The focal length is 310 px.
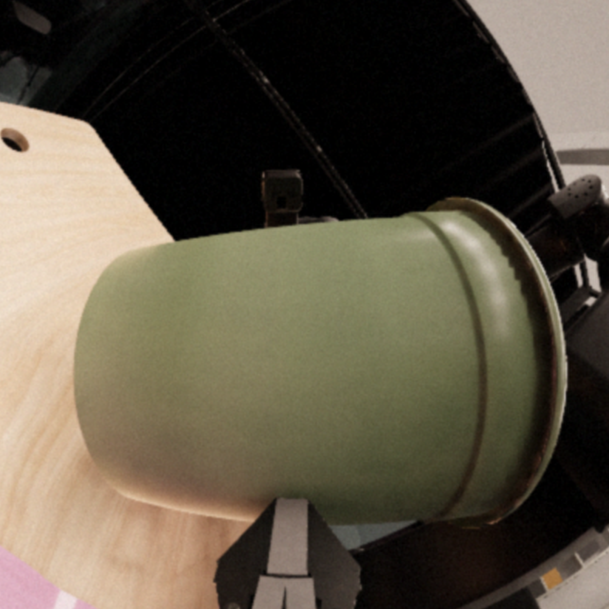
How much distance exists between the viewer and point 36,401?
15.3cm

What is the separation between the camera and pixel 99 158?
41.4 centimetres

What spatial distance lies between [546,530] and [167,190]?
1580 mm

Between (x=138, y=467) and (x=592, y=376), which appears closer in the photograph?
(x=138, y=467)

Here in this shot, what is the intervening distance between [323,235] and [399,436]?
0.089 metres

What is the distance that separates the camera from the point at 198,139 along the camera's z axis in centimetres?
120.5

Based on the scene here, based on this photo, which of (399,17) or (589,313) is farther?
(399,17)

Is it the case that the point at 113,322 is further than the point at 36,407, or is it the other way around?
the point at 36,407

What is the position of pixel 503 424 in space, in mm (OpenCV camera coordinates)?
(73, 45, 93)

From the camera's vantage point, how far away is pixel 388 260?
0.119m

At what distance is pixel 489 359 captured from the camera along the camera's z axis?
9.6 cm

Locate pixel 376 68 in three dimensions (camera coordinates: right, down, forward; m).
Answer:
(0.314, -1.055, 1.088)

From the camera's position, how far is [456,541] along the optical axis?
0.967 feet

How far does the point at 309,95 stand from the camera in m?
1.120

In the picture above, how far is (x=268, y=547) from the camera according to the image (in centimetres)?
8.0

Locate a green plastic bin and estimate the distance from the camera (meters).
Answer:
(442, 322), 0.104 meters

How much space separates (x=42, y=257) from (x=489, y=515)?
39.7 centimetres

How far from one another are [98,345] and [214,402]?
57 millimetres
